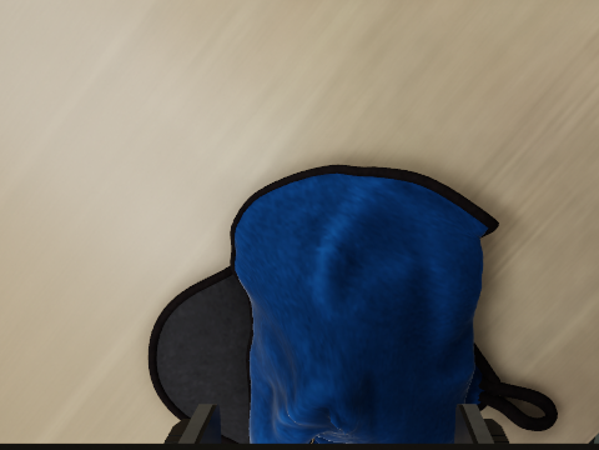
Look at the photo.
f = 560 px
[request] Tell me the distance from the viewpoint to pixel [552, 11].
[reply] 283 millimeters
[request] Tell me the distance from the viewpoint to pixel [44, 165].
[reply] 298 millimeters
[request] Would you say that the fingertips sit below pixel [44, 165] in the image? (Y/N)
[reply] Y
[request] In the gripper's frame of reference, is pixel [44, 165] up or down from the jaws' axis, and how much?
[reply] up by 87 millimeters
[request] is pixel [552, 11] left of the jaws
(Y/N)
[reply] N
